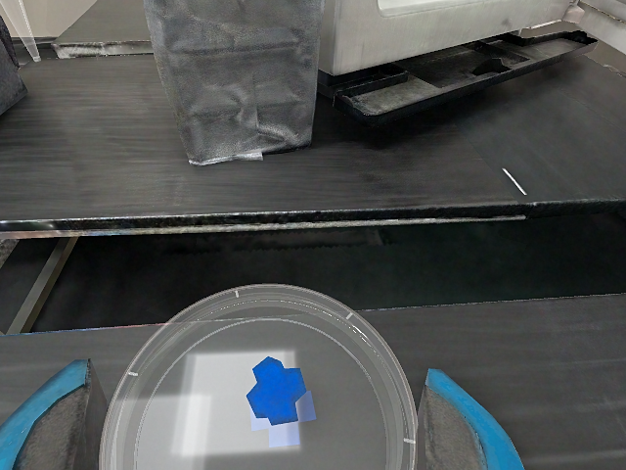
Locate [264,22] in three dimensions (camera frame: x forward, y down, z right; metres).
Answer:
(0.196, -0.116, -0.027)

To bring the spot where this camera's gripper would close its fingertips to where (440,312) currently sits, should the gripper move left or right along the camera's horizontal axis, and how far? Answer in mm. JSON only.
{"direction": "right", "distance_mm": 71}

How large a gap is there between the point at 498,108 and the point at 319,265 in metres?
0.218

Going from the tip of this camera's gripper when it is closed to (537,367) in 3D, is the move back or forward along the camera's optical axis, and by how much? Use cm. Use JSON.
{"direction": "forward", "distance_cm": 2.4}

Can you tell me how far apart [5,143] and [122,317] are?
6.57 inches

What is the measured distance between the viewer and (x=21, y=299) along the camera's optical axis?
33.4cm

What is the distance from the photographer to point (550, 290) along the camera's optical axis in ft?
1.222

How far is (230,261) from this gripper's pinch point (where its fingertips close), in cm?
26.8

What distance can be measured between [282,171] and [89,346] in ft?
0.480

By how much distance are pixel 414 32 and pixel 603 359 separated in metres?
0.234

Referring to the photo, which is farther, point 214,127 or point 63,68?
point 63,68

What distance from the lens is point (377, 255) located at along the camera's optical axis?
15.59 inches

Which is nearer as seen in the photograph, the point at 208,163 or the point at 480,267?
the point at 208,163

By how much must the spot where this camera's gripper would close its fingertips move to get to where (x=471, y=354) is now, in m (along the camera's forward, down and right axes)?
(0.026, 0.000, 0.079)

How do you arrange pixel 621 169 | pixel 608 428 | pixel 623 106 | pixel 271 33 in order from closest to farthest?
pixel 608 428
pixel 271 33
pixel 621 169
pixel 623 106

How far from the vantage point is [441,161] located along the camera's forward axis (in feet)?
0.834

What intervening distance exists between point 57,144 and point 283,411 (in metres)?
0.248

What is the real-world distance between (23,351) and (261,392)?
10.2 centimetres

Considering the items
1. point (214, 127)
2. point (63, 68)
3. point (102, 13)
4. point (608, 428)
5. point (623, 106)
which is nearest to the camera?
point (608, 428)

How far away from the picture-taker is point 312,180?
0.757 feet

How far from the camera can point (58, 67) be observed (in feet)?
1.146

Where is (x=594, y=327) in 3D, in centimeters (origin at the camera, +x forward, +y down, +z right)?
(15.9, 3.9, 11.9)

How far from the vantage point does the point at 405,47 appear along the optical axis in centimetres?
27.1

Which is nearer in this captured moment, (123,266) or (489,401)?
(489,401)

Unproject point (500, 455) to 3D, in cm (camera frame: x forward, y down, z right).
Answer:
(8.9, 5.3, 4.5)

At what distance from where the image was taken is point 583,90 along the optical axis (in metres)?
0.348

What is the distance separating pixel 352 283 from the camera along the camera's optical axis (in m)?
0.366
